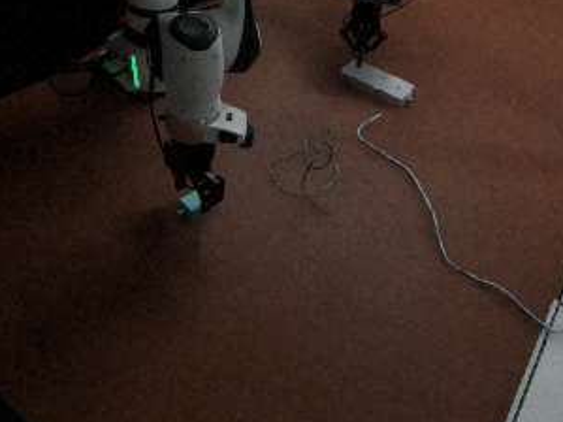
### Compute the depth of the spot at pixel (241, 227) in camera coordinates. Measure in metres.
0.909m.

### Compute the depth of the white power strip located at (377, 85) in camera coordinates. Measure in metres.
1.239m.

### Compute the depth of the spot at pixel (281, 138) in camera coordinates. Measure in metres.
1.091m.

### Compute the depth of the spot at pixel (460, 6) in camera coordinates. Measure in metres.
1.685m.

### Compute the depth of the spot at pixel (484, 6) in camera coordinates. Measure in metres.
1.713m.

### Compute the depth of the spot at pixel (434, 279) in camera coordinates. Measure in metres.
0.895m.

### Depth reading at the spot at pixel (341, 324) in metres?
0.806m.

